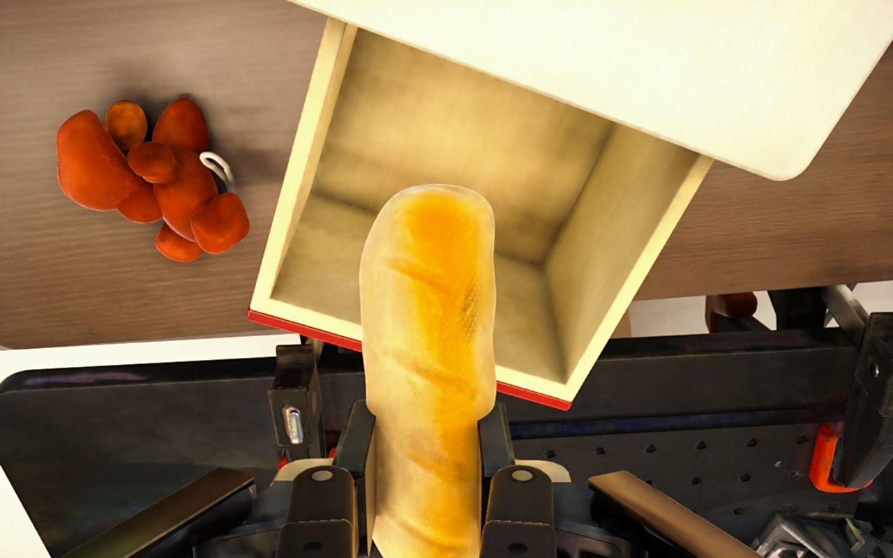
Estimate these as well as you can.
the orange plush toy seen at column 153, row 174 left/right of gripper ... left
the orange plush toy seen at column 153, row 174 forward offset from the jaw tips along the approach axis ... 4.0 in
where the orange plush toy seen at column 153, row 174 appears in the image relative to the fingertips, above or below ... above
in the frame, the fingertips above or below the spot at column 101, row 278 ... below
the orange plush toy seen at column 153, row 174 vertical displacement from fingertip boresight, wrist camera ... 2.3 in up
